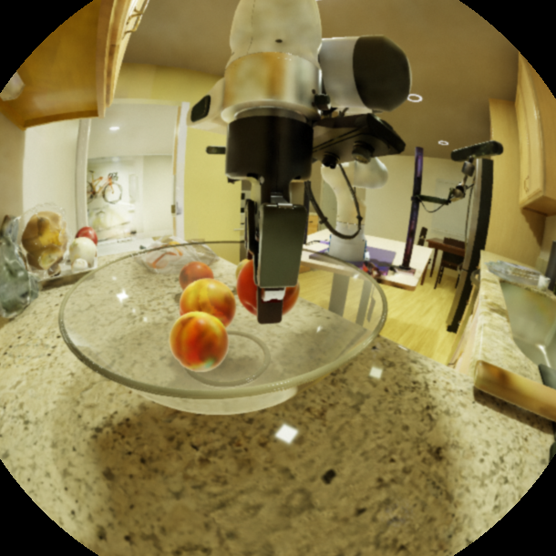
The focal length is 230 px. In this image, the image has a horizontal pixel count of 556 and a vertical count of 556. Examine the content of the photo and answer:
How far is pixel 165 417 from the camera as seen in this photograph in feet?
0.511

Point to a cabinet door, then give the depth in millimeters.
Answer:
(108,96), 363 millimeters

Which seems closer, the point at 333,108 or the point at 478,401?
the point at 478,401

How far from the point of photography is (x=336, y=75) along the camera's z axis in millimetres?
165

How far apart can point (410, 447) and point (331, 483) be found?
0.076 m

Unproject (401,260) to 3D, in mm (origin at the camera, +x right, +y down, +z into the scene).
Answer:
(578, -82, 959)

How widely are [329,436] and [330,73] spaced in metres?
0.343

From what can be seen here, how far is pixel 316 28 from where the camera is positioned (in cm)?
11.0

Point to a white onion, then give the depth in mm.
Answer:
(85, 246), 458 mm

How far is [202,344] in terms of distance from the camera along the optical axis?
0.175 meters

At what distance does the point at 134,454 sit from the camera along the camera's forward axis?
0.373 feet

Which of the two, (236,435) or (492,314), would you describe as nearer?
(236,435)

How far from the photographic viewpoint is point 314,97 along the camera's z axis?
136 mm

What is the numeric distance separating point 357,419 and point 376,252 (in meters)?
0.969

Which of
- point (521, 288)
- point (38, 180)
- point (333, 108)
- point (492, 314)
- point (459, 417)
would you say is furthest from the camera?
point (521, 288)

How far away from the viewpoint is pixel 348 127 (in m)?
0.147

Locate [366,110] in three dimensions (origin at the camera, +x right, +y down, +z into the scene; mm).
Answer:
(237, -443, 460)

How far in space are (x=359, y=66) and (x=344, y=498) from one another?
0.364 meters

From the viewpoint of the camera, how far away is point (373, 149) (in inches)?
6.15

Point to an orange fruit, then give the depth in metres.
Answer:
[198,338], 0.175 metres
